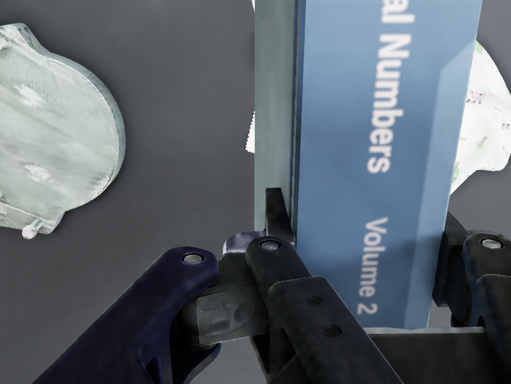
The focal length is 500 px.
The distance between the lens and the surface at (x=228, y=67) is 433 mm.
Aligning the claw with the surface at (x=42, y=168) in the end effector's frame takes 217 mm to the left and 80 mm down.
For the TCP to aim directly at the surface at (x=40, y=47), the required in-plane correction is 207 mm to the left and 23 mm up.
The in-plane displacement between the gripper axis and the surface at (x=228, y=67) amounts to 49 mm to the left and 6 mm up.
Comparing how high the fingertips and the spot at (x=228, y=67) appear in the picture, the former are lower.
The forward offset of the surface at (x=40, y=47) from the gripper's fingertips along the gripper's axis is 285 mm.
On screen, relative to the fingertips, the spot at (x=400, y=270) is lower.
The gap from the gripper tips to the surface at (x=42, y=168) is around 358 mm.
